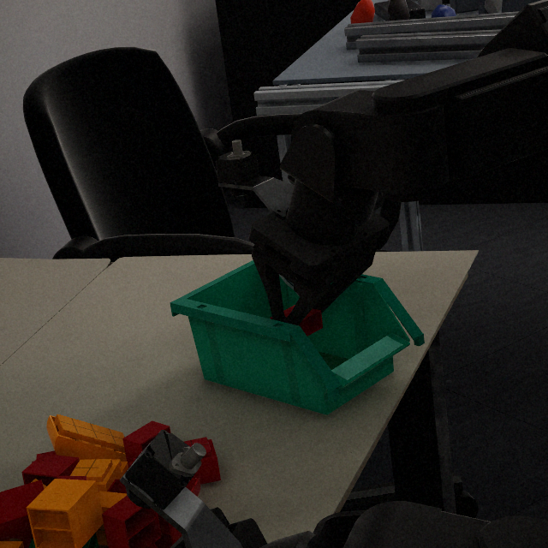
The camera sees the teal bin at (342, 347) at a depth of 1.2m.
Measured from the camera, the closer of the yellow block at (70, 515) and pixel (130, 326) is the yellow block at (70, 515).
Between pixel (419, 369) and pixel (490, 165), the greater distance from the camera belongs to pixel (419, 369).
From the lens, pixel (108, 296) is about 1.4m away.
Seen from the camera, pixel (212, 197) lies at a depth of 2.3m.
